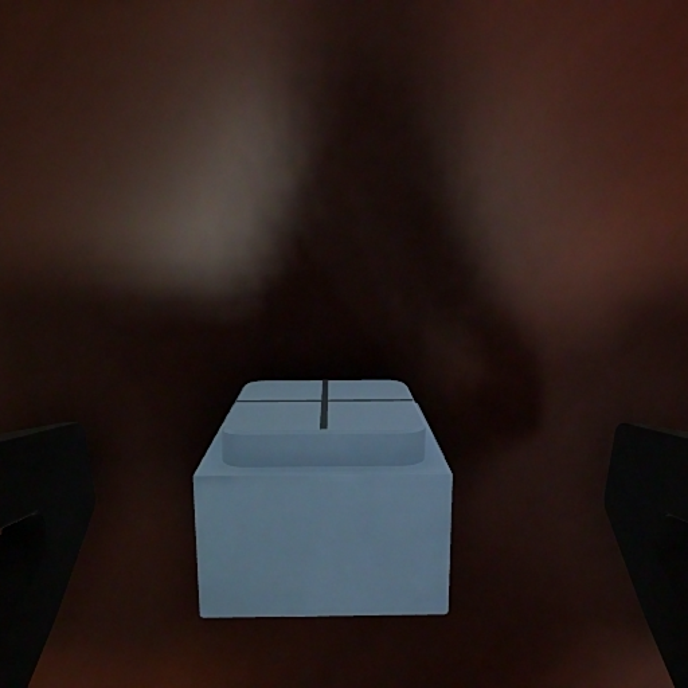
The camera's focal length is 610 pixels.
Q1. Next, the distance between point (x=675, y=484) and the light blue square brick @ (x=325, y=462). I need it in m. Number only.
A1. 0.042

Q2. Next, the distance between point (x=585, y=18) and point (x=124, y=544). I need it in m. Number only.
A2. 0.117

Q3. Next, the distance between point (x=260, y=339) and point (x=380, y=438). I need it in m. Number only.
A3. 0.036

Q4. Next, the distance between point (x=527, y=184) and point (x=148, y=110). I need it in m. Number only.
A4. 0.062

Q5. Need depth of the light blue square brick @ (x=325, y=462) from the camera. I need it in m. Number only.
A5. 0.077

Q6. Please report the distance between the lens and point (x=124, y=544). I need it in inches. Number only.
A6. 4.3

